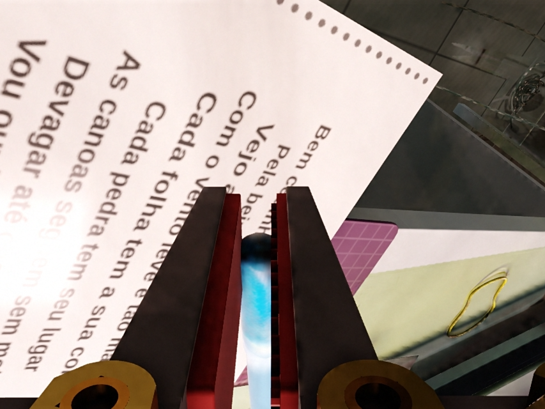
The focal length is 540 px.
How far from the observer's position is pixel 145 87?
161 millimetres

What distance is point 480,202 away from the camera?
748 mm

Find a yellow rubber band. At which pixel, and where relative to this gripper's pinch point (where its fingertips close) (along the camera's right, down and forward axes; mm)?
(496,279), offset (165, 46, 282)

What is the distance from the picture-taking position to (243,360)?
0.921 ft

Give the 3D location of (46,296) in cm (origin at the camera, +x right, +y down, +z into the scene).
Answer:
(-7.9, 3.2, 19.0)

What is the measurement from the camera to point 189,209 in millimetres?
199

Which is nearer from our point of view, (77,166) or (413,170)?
(77,166)

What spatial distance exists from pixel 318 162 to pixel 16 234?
113 millimetres

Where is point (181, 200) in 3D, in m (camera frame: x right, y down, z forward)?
(-0.033, -0.001, 0.195)

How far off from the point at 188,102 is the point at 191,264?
4.01 inches

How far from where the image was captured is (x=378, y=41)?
0.643 feet

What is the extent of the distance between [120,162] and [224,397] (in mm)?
117

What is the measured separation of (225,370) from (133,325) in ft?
0.05

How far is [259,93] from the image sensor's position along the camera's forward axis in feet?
0.60

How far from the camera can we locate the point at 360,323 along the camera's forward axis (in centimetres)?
6.7

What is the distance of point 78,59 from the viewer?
14.6 cm

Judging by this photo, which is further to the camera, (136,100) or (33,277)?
(33,277)

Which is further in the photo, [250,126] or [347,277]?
[347,277]
